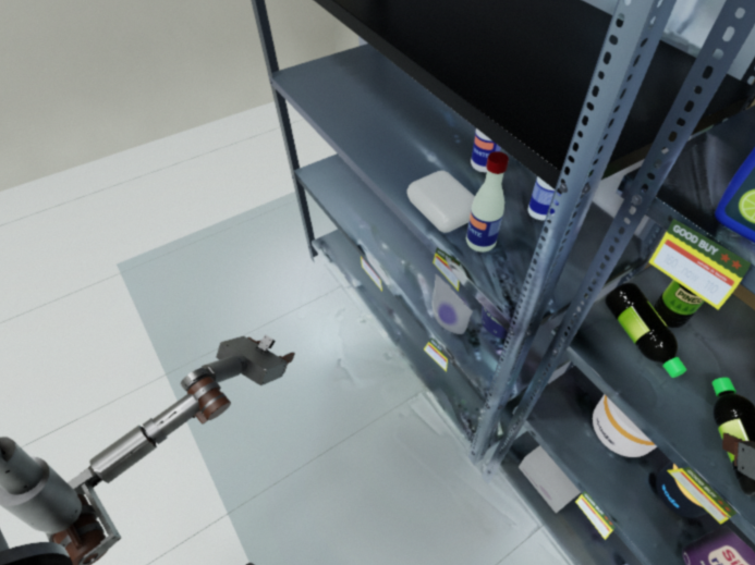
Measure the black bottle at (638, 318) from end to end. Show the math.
Physical size: about 16.4 cm
Edges: (615, 287), (669, 360)
Size in pixels = sqrt((669 - 615)^2 + (360 - 287)^2) = 91 px
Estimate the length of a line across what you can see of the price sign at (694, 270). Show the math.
Physical size: about 6.7 cm
Edges: (685, 287), (712, 241)
Size in pixels = sqrt((712 - 685)^2 + (287 - 241)^2) = 53 px
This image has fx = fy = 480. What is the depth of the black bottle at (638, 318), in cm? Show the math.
Depth = focal length * physical size / size in pixels = 480 * 16.4 / 91 = 86.5 cm
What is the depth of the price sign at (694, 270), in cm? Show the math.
Depth = focal length * physical size / size in pixels = 480 * 6.7 / 53 = 60.7 cm
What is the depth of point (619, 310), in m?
0.933
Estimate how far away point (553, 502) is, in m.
1.452
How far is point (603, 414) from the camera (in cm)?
117.0
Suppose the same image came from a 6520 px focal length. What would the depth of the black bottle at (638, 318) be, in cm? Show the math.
Depth = focal length * physical size / size in pixels = 6520 * 16.4 / 91 = 1175.0 cm
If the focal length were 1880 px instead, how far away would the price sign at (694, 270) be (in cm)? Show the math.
Depth = focal length * physical size / size in pixels = 1880 * 6.7 / 53 = 237.7 cm
